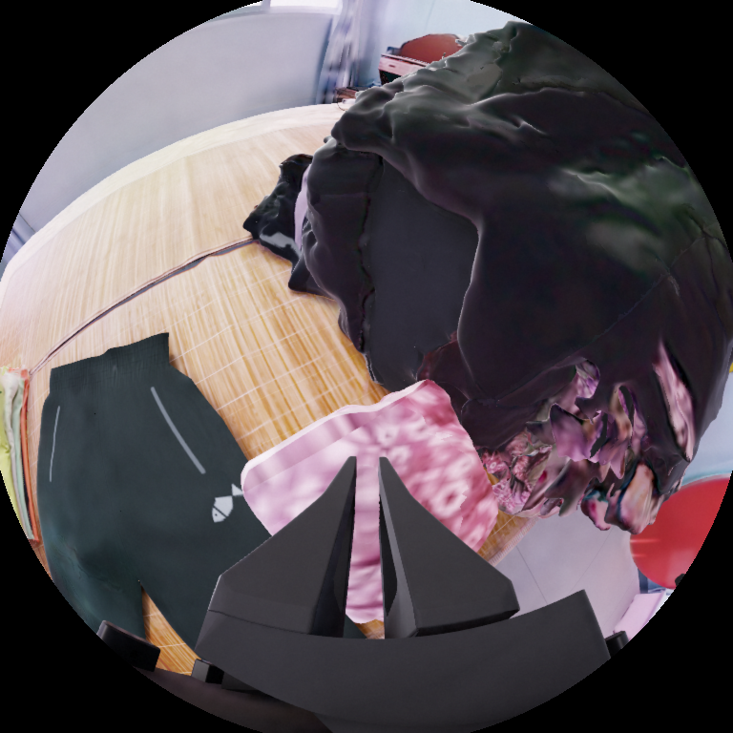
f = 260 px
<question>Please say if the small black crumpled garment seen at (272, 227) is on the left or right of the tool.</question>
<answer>left</answer>
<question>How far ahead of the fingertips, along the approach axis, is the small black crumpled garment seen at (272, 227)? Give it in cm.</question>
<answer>36.8 cm</answer>
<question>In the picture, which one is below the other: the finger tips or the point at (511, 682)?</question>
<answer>the point at (511, 682)</answer>
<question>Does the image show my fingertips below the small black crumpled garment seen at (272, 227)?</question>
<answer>yes</answer>
